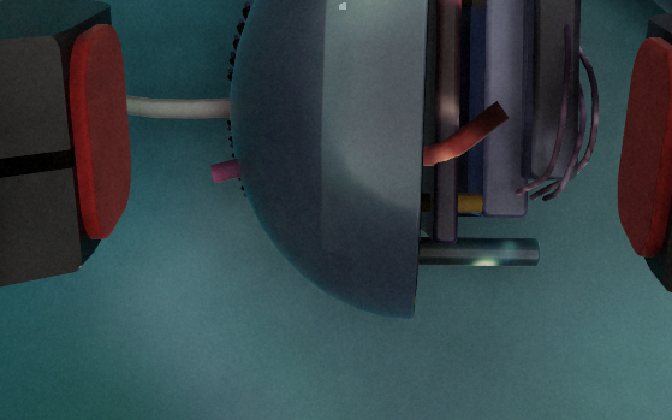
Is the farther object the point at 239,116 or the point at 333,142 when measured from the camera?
the point at 239,116

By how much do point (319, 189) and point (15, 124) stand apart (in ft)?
0.179

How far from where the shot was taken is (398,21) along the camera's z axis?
15.1 cm

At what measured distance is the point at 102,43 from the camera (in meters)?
0.143

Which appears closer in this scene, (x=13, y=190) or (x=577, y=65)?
(x=13, y=190)

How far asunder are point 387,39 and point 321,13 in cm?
1.3

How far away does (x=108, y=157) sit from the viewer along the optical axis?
147 millimetres

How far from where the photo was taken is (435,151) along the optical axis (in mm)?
168

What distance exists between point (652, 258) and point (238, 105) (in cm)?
8.6

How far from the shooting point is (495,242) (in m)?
0.192

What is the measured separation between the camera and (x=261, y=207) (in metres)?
0.177

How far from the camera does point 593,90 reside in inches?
6.49

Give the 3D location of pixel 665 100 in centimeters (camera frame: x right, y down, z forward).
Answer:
(5.0, -1.7, 12.9)

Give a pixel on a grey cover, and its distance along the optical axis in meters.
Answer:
(321, 175), 0.156 meters

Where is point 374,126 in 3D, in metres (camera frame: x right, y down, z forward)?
(0.007, -0.015, 0.153)

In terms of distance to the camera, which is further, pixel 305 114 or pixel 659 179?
pixel 305 114

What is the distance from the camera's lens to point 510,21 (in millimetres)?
178
